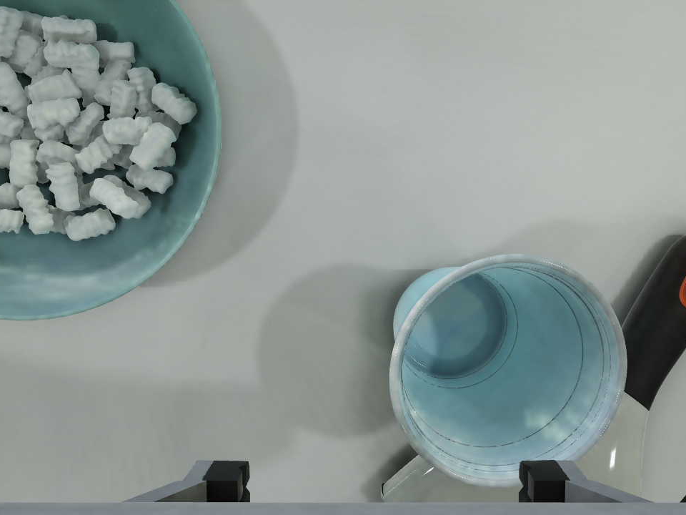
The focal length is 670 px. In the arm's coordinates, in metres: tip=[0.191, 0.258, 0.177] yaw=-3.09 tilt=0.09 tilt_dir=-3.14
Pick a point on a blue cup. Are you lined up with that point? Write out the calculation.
Blue cup: at (465, 369)
Where the gripper would land: (349, 349)
Error right in the image: about 0.065 m
Error up in the image: about -0.012 m
Image right, in the arm's axes = (cos(yaw), sin(yaw)) = (cos(-3.09), sin(-3.09)) = (-0.999, -0.052)
Image up, in the arm's axes = (-sin(yaw), cos(yaw)) = (0.052, -0.999)
Move = error right * image right + error up * image up = 0.065 * (-0.999, -0.052) + (-0.012) * (0.052, -0.999) = (-0.066, 0.009) m
New position = tip + move = (0.191, 0.258) + (-0.066, 0.009) = (0.125, 0.267) m
Length of the move = sqrt((-0.066)^2 + 0.009^2) = 0.067 m
Lined up (within 0.02 m)? 0.067 >= 0.02, so no
